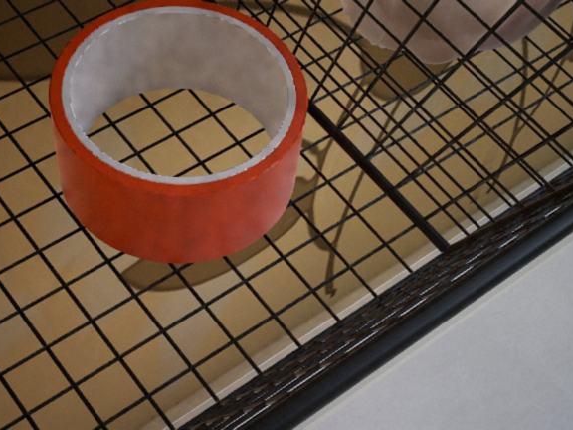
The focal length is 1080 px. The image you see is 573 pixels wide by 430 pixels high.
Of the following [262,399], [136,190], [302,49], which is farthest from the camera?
[302,49]

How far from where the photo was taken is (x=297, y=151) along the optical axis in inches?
8.31

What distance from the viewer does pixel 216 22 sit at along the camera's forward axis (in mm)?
221

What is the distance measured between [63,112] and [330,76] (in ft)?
0.227

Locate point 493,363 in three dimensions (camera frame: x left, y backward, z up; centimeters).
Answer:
(-10.8, -56.0, -7.8)

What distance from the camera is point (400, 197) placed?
22.8cm

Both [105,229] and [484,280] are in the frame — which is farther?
[105,229]

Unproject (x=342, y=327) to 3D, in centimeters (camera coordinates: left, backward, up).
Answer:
(-1.0, -19.9, -2.1)

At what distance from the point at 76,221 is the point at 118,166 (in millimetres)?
27

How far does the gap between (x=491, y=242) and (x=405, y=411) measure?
379mm

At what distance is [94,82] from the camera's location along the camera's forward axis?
0.222m

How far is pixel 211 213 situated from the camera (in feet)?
0.660

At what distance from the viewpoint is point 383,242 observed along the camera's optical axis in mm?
223

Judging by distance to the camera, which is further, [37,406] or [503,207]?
[503,207]

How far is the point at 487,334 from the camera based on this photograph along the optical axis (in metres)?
0.570

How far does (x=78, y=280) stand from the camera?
211mm

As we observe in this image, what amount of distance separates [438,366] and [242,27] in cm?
36.8

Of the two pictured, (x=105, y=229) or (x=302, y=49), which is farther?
(x=302, y=49)

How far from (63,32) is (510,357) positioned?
377mm

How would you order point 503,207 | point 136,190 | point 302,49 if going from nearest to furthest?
point 136,190 < point 302,49 < point 503,207

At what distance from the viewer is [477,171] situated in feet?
0.772

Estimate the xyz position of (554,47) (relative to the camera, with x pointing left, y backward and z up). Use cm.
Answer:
(-6.5, -26.0, 4.1)
